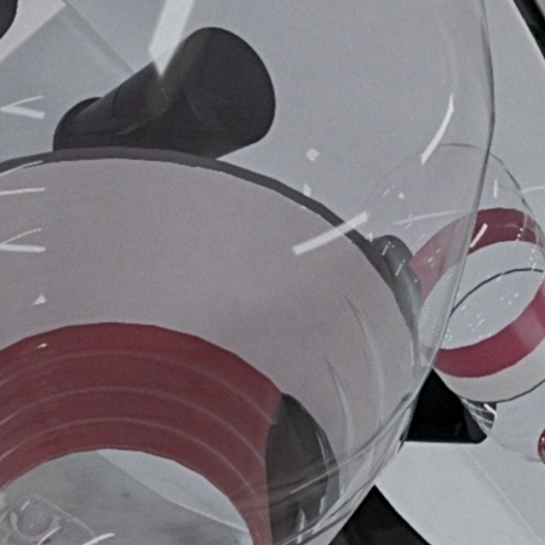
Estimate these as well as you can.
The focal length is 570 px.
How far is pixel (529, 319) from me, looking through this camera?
Looks like 18.5 centimetres.
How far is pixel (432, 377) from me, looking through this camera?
Looks like 28.4 centimetres.
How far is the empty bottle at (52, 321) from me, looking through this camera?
Looks like 2.3 centimetres.
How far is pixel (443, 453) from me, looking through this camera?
Looks like 41.3 centimetres.
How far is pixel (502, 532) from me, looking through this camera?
Looks like 49.3 centimetres.
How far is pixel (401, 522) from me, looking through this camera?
Looks like 7.3 centimetres.
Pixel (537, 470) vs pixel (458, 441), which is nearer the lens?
Pixel (458, 441), it seems.
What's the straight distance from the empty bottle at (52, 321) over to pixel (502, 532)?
Close to 58.4 centimetres.
